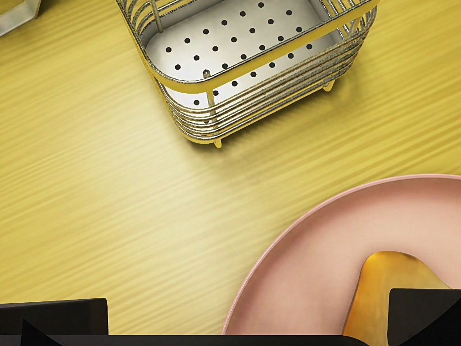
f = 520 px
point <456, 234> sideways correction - Right 11 centimeters
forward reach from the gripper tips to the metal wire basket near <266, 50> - 7 centimeters
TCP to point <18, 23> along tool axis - 19 centimeters
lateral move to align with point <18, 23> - Left 13 centimeters
